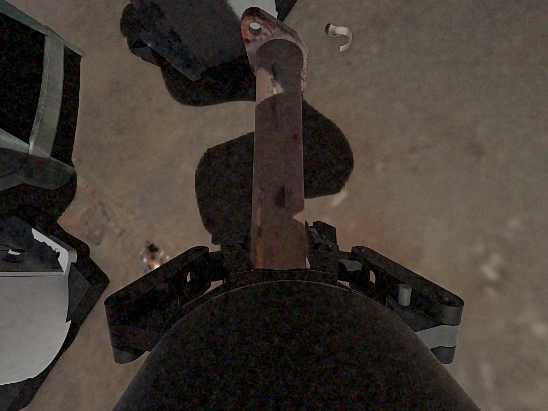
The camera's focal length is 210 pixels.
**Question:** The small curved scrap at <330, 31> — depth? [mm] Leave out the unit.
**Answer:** 265

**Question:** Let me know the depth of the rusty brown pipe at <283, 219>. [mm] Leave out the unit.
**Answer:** 152

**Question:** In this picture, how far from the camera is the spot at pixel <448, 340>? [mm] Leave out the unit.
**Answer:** 78

